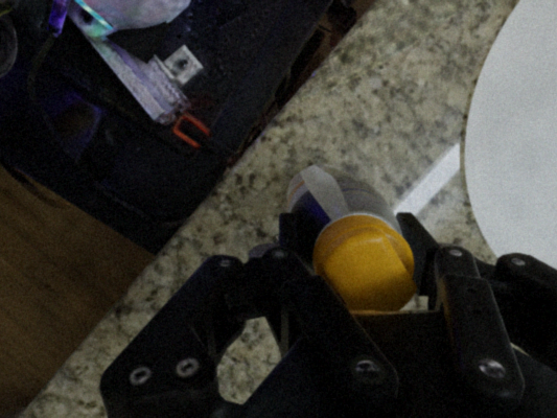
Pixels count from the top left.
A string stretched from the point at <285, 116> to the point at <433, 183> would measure 152 millimeters.
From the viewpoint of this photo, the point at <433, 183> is 335 millimeters away.
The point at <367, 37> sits 325 millimeters from the camera.
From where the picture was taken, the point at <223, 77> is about 436 millimeters away.
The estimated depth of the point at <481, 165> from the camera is 445 millimeters.
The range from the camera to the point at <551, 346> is 107 millimeters.
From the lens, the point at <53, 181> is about 469 millimeters away.
